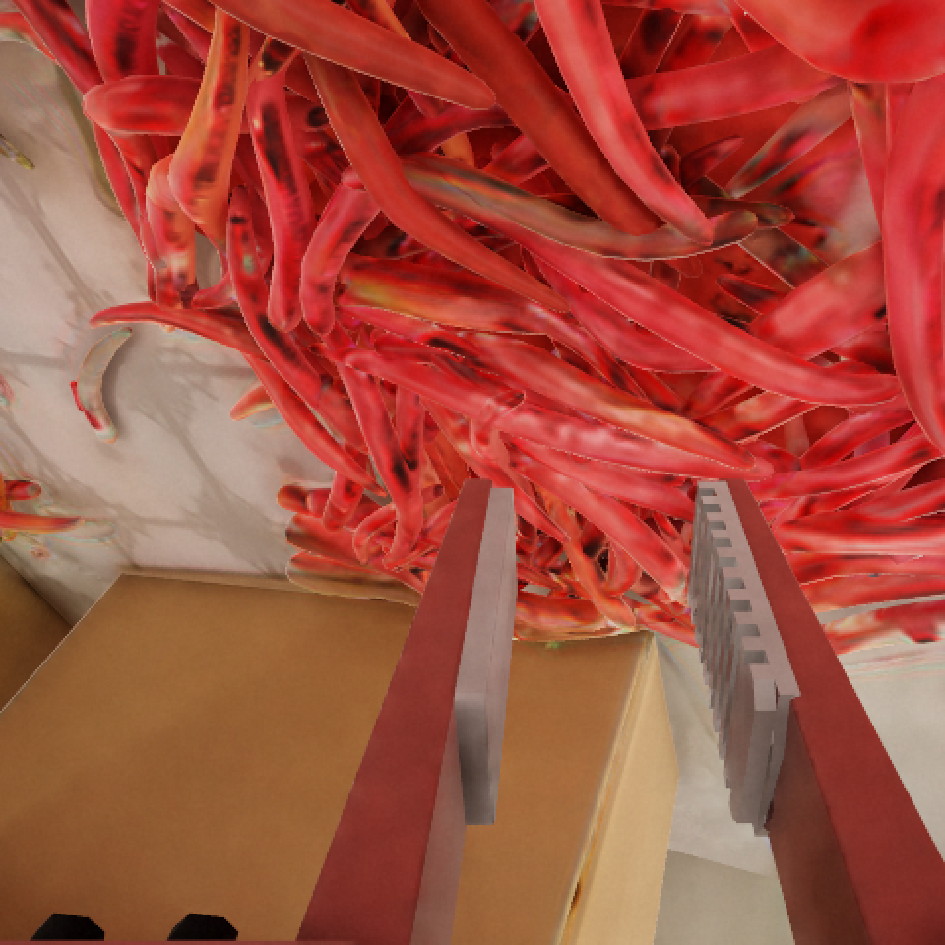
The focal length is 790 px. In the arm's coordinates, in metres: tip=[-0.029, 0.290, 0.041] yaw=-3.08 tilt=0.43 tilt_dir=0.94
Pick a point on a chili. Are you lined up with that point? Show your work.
Chili: pixel (290, 367)
Going straight down, the gripper lands at: (690, 274)
Error right in the picture ≈ -0.099 m
Error up in the picture ≈ -0.042 m
Picture right, in the arm's axes = (cos(yaw), sin(yaw)) = (cos(-3.08), sin(-3.08)) = (-0.998, -0.062)
Picture up, in the arm's axes = (-sin(yaw), cos(yaw)) = (0.062, -0.998)
Move = error right · picture right + error up · picture up = -0.099 · (-0.998, -0.062) + (-0.042) · (0.062, -0.998) = (0.096, 0.048) m
New position = tip + move = (-0.029, 0.290) + (0.096, 0.048) = (0.067, 0.338) m
Distance to move = √(0.096² + 0.048²) = 0.107 m
Lined up (within 0.02 m)? 0.107 ≥ 0.02, so no
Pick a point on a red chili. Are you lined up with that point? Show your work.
Red chili: pixel (426, 73)
Going straight down, the gripper lands at: (690, 274)
Error right in the picture ≈ -0.040 m
Error up in the picture ≈ 0.044 m
Picture right, in the arm's axes = (cos(yaw), sin(yaw)) = (cos(-3.08), sin(-3.08)) = (-0.998, -0.062)
Picture up, in the arm's axes = (-sin(yaw), cos(yaw)) = (0.062, -0.998)
Move = error right · picture right + error up · picture up = -0.040 · (-0.998, -0.062) + 0.044 · (0.062, -0.998) = (0.043, -0.041) m
New position = tip + move = (-0.029, 0.290) + (0.043, -0.041) = (0.014, 0.249) m
Distance to move = √(0.043² + (-0.041)²) = 0.059 m
Lined up (within 0.02 m)? 0.059 ≥ 0.02, so no
